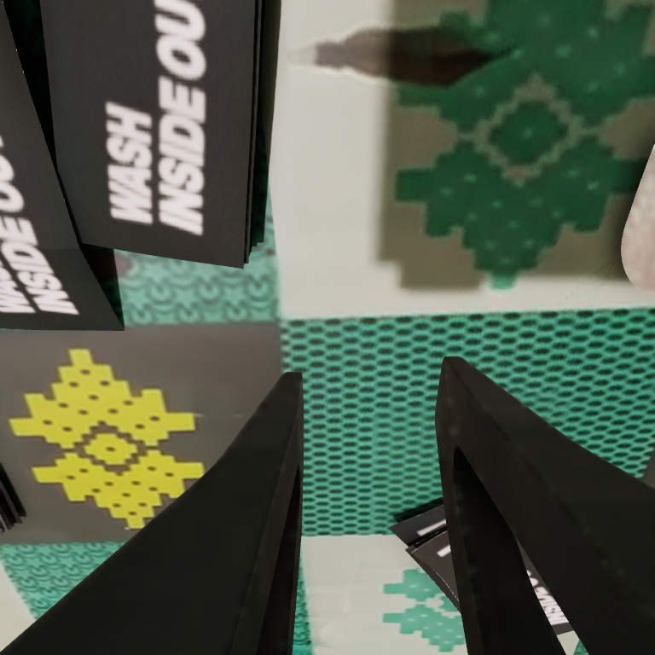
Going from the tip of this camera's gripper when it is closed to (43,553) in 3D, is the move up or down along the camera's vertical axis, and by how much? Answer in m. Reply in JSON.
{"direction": "down", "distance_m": 0.073}

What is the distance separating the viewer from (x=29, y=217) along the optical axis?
129 mm

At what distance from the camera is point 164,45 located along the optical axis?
10.9 cm

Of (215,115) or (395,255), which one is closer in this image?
(215,115)

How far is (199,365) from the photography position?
0.167m

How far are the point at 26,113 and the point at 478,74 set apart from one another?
92 mm

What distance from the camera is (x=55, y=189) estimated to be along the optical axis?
0.125 metres

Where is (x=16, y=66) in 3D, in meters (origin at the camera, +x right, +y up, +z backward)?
(-0.059, 0.049, -0.110)

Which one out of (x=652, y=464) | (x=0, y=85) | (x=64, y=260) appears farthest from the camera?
(x=652, y=464)

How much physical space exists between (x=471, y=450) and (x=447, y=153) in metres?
0.078

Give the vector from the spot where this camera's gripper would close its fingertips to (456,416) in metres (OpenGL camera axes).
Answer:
(0.011, -0.002, 0.015)

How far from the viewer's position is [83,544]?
215 millimetres

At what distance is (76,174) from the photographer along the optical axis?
124 millimetres

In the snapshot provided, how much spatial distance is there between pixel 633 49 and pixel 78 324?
146 mm

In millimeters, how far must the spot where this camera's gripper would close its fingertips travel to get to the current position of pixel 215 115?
64

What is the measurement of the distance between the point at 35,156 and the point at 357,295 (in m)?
0.080

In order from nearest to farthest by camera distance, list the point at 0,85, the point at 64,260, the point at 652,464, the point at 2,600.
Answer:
the point at 0,85
the point at 64,260
the point at 652,464
the point at 2,600

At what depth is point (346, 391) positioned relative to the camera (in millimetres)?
172

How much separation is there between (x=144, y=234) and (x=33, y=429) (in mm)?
88

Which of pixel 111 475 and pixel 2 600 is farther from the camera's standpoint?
pixel 2 600

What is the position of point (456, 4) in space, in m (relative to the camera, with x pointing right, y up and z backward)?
(0.025, 0.064, -0.115)

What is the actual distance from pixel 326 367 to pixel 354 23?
8.8 centimetres

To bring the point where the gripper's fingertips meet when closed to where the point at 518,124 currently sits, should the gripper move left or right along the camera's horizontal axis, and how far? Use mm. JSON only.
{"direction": "right", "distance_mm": 35}

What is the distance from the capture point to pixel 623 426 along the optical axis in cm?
18.0

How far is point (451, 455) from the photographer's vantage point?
0.088m

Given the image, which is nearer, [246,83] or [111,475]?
[246,83]

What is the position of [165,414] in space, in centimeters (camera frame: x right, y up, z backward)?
(-4.9, -2.7, -17.8)
